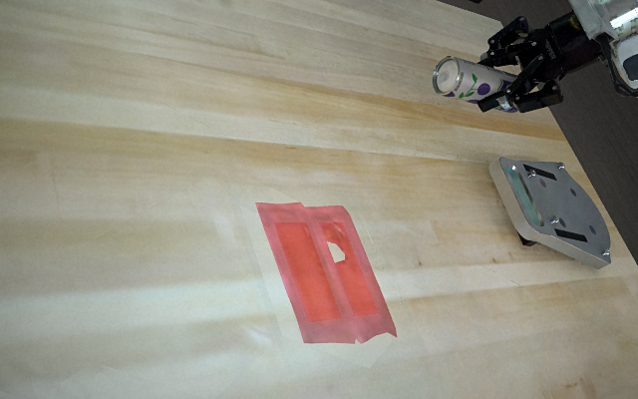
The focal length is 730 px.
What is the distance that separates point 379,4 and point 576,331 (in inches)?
22.88

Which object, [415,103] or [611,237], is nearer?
[415,103]

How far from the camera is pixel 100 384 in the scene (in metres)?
0.549

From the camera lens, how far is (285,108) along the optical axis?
0.873m

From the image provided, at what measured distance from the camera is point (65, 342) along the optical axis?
550 mm

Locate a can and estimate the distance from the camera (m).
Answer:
(459, 77), 0.943 m

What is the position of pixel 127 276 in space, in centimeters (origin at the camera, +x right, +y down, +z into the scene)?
(-16.1, 6.5, 61.4)

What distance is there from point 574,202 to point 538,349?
0.318 m

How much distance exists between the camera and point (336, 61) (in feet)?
3.281

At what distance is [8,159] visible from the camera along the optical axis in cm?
60.5

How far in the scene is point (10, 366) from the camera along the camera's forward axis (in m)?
0.516

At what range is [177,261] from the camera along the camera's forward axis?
654 mm

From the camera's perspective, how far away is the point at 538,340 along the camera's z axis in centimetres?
93.7

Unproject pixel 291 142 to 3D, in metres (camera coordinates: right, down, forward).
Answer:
(-0.032, -0.066, 0.846)

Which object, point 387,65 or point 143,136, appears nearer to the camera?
point 143,136

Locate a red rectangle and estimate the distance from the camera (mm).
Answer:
(313,304), 725 mm

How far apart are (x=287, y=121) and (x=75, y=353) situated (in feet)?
1.320

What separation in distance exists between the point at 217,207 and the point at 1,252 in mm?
218

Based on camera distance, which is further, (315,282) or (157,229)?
(315,282)
